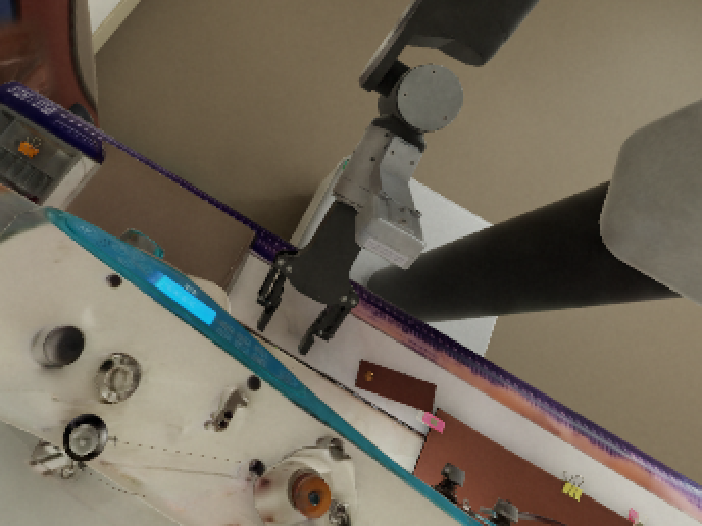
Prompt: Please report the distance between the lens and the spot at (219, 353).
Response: ~29.8 cm

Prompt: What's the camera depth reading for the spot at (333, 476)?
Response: ~30.8 cm

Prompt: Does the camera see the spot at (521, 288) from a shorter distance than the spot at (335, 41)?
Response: yes

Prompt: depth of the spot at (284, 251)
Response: ~48.0 cm

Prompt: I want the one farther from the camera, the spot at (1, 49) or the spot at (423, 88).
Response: the spot at (1, 49)

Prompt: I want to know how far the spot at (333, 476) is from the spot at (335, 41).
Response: ~147.4 cm

